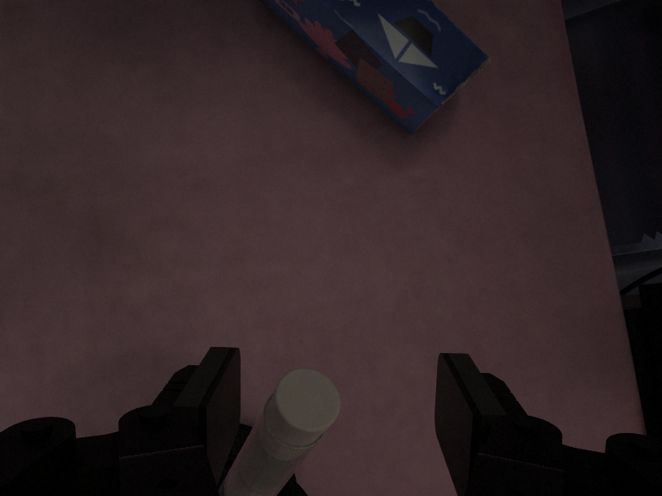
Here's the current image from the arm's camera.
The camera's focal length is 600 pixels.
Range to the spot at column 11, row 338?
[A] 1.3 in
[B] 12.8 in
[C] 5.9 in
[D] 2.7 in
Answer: B
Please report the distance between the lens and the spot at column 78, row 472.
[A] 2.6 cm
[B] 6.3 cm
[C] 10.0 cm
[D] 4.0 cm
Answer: C
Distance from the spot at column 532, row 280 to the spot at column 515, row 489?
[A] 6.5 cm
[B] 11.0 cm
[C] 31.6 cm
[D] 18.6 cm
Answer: C
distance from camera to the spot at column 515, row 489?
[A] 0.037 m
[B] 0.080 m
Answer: B
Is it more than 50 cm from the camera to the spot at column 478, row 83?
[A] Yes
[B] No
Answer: B
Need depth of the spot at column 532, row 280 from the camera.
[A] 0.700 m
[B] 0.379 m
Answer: B
